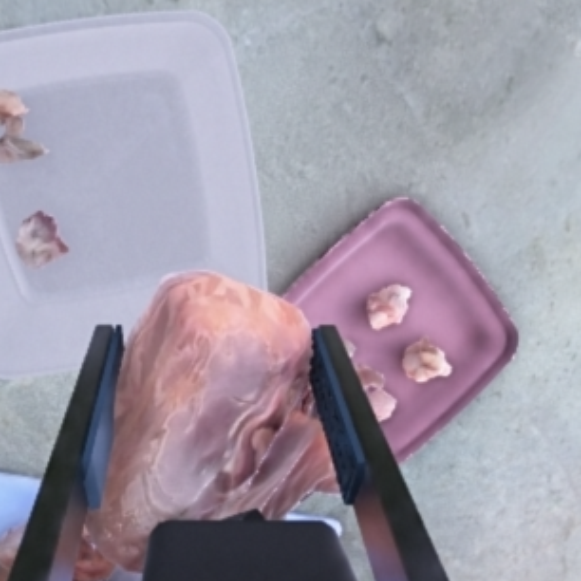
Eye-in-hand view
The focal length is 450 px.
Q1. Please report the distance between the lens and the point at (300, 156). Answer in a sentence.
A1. The camera sees the point at (300, 156) at a depth of 0.302 metres.

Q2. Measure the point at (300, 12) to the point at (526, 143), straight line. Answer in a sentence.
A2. The distance from the point at (300, 12) to the point at (526, 143) is 0.187 metres.

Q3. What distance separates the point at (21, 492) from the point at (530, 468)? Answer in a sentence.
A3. The distance separating the point at (21, 492) and the point at (530, 468) is roughly 0.423 metres.

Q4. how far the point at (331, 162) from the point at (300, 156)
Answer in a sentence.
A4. The straight-line distance between the point at (331, 162) and the point at (300, 156) is 0.022 metres.

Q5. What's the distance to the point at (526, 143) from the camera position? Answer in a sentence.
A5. From the lens, the point at (526, 143) is about 0.359 metres away.

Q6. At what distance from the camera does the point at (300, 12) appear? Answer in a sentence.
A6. The z-distance from the camera to the point at (300, 12) is 0.277 metres.

